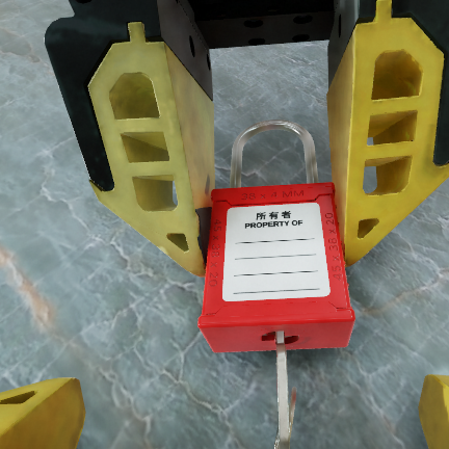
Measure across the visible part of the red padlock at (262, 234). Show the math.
True size ~ 3.6 cm
Endpoints: (209, 237), (339, 232)
Size in the image = sqrt((339 - 209)**2 + (237 - 232)**2) = 130 px
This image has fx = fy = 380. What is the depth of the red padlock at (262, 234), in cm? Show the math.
Depth = focal length * true size / size in the image = 380 * 3.6 / 130 = 10.5 cm
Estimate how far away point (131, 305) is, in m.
0.132
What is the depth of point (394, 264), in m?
0.140
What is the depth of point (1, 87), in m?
0.209
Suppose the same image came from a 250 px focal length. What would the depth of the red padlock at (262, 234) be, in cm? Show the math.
Depth = focal length * true size / size in the image = 250 * 3.6 / 130 = 6.9 cm
